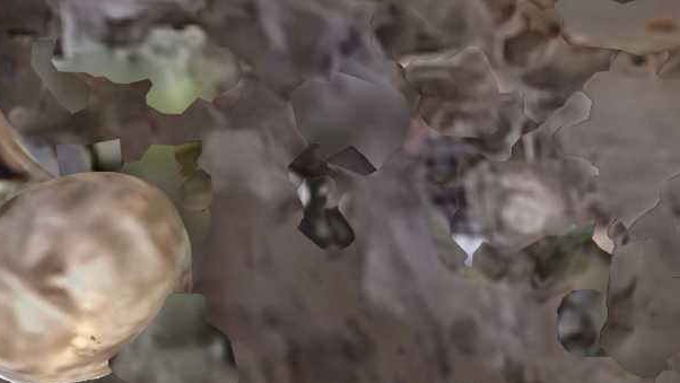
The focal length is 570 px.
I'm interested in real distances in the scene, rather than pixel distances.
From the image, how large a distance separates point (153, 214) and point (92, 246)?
1.5 centimetres

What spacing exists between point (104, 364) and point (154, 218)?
0.113ft

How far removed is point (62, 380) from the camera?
11.6cm

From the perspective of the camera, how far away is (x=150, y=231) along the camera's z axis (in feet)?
0.38

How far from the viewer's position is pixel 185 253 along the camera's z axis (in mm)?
126

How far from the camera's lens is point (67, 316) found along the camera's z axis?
0.350 feet

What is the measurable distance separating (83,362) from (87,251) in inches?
1.00

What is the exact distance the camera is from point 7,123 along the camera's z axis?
0.446 ft

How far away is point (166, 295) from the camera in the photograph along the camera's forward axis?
0.399 feet

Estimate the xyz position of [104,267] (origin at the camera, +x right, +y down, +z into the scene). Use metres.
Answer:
(-0.046, 0.015, 0.108)

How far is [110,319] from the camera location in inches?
4.39

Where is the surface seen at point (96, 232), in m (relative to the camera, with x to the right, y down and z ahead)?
(-0.048, 0.008, 0.108)

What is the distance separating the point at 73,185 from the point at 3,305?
2.6cm

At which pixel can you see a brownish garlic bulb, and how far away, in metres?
(31, 319), 0.105 metres

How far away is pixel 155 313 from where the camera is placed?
121 millimetres
